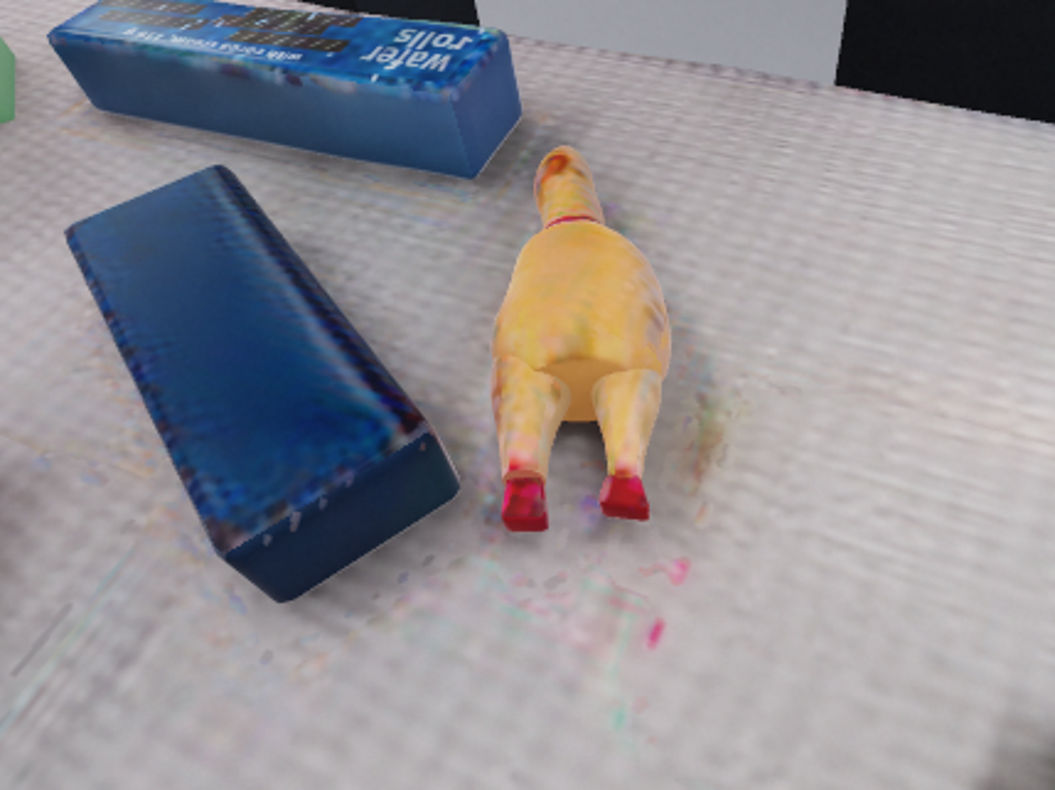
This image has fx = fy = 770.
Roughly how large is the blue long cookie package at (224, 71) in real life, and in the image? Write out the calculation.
Actual size ~ 21.5 cm
Endpoints: (54, 50), (523, 109)
Apparent size = sqrt((523 - 54)**2 + (109 - 50)**2) = 473 px
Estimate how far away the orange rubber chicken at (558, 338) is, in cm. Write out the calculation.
Actual size ~ 5.1 cm
Endpoints: (491, 338), (671, 338)
Apparent size = 671 - 491 = 180 px
Distance from the camera = focal length * actual size / apparent size = 770 * 5.1 / 180 = 21.8 cm
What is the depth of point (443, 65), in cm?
29.4
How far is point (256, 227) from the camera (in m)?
0.25
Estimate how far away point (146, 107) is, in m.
0.35
